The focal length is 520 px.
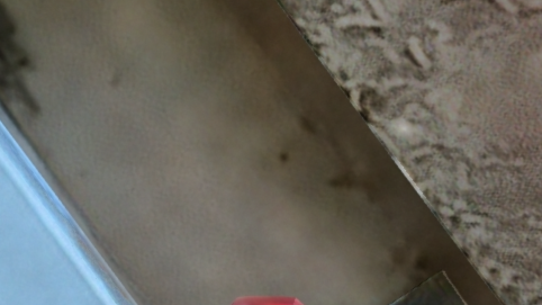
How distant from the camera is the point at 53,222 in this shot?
0.206 m

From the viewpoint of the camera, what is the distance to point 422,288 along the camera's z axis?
0.183 metres

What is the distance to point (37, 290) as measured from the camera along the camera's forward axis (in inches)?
8.44

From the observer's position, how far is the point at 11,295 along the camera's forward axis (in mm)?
218
